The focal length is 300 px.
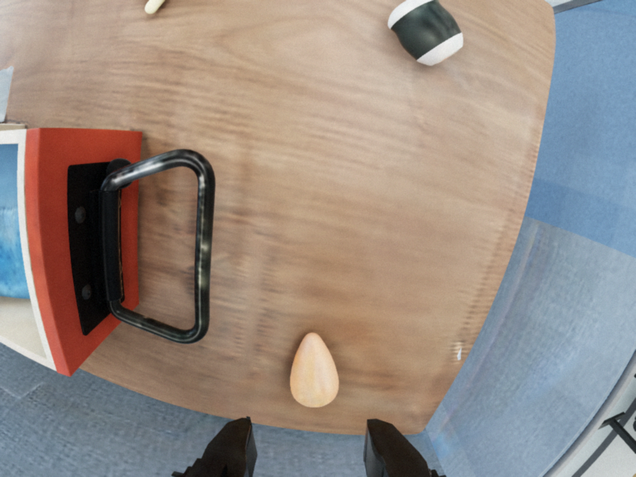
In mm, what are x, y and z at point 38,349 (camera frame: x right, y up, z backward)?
(-146, -58, -100)

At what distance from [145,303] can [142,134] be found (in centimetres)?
11.4

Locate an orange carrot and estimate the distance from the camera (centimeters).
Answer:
(315, 364), 17.3 centimeters

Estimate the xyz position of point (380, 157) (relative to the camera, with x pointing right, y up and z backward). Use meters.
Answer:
(0.036, 0.046, -0.165)

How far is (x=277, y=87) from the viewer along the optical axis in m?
0.152

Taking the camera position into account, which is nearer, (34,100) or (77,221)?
(77,221)

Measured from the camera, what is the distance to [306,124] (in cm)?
15.8

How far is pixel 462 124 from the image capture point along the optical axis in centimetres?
16.1

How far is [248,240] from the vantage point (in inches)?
6.86

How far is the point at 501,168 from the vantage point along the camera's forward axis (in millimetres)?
169

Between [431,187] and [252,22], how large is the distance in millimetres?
146

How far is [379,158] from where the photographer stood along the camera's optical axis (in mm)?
165

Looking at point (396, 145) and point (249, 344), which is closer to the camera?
point (396, 145)

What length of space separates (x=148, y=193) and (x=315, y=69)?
124mm

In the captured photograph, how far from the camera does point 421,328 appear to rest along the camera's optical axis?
0.645 ft

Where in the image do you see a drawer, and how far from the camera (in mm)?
(58,321), 95 mm

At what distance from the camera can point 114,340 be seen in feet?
0.626

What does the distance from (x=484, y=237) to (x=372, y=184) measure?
87 millimetres
